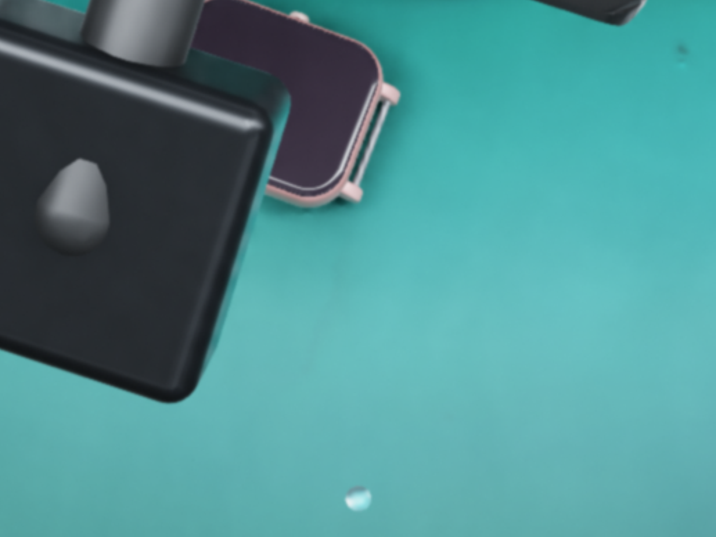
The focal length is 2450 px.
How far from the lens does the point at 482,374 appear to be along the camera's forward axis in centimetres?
55.1

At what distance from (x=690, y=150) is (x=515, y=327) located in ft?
0.189

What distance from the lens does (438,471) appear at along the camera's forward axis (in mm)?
547

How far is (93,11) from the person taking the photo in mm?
306

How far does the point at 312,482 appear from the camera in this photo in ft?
1.792

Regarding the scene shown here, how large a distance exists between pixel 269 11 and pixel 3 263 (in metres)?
0.248

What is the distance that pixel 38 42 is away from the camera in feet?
0.991

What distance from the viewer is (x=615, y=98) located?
562 mm

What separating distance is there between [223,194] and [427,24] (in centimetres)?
26.7

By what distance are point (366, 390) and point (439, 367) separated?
0.057ft

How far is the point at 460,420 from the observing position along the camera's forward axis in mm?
549

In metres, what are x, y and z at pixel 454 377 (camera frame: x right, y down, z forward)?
(0.022, 0.024, 0.551)

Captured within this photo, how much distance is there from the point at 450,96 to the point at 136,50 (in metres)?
0.263

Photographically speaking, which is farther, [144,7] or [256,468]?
[256,468]

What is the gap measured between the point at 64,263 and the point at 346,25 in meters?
0.263

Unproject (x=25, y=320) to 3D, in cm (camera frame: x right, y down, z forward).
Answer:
(-4.2, 0.7, 31.1)

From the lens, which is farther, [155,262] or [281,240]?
[281,240]

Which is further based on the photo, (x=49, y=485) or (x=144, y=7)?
(x=49, y=485)

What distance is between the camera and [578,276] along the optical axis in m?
0.555

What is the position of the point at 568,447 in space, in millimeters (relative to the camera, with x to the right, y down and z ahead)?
(47, 40, 549)

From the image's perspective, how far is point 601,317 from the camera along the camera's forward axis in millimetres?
554
